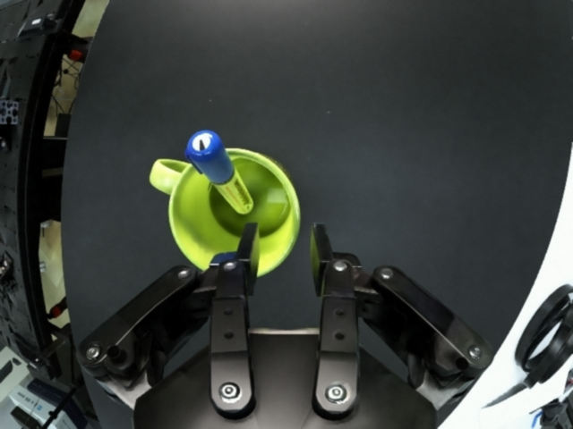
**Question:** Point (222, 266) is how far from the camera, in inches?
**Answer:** 4.1 inches

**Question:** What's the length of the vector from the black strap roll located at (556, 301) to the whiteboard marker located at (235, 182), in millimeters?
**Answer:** 575 millimeters

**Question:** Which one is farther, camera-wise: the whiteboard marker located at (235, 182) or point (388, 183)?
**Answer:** Point (388, 183)

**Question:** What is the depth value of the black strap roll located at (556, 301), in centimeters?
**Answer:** 29.1 centimeters

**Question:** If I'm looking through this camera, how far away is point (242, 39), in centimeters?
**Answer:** 22.4 centimeters

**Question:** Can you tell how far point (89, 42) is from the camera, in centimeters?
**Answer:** 23.6 centimeters

